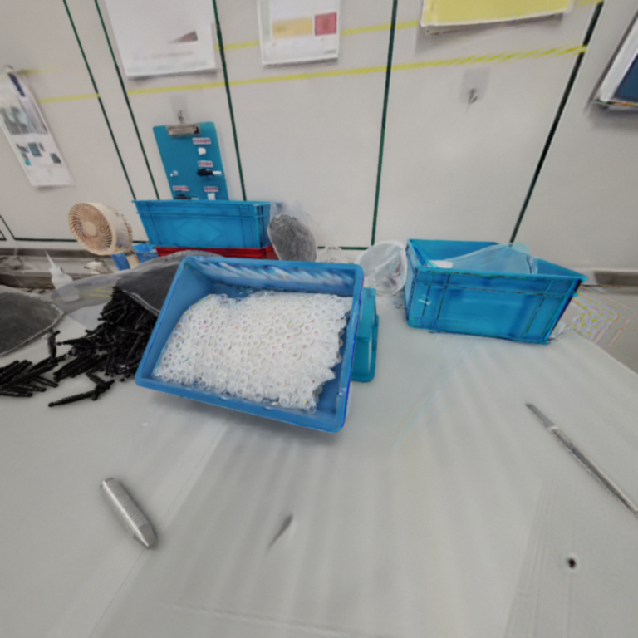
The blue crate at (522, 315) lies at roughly 363 mm from the camera.
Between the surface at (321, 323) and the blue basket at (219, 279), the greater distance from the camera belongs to the blue basket at (219, 279).
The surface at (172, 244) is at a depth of 639 mm.
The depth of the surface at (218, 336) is 272 mm.
